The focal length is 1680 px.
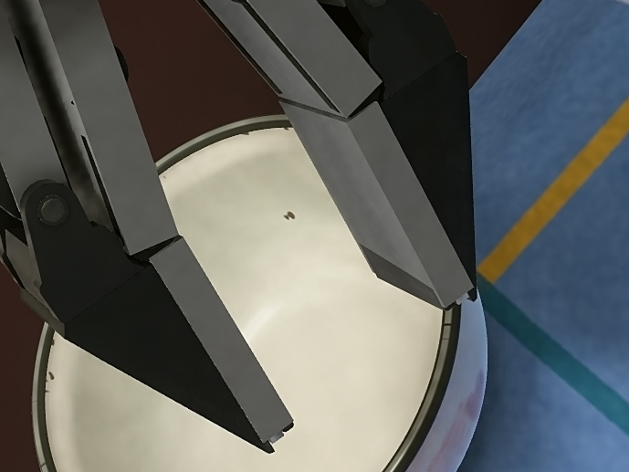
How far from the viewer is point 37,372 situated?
38.1 centimetres

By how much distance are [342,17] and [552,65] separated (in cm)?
13.6

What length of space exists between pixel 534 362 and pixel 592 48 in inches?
3.08

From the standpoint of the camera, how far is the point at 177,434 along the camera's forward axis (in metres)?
0.40

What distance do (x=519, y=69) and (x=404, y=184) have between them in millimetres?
163

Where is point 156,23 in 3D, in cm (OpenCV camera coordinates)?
(-6.0, -8.1, 64.4)

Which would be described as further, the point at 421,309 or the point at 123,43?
the point at 123,43

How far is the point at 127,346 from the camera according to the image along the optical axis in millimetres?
250

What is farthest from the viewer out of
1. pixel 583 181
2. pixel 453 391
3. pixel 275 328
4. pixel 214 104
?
pixel 214 104

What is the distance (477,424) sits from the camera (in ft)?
1.21

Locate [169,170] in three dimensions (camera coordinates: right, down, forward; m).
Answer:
(-0.033, -0.015, 0.387)

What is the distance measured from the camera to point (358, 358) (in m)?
0.39

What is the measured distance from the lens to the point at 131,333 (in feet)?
0.82

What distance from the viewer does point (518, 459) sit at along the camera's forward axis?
361mm

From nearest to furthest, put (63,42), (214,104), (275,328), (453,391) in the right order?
1. (63,42)
2. (453,391)
3. (275,328)
4. (214,104)

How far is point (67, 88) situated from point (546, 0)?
22.0 centimetres

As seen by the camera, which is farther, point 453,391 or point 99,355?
point 453,391

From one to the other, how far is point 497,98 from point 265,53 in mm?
163

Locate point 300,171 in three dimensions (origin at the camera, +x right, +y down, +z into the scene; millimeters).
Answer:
(-3, -15, 386)

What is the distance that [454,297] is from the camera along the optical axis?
10.69 inches

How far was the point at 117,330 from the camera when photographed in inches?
9.81

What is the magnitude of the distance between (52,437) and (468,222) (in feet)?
0.47

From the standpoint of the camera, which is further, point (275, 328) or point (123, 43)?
point (123, 43)
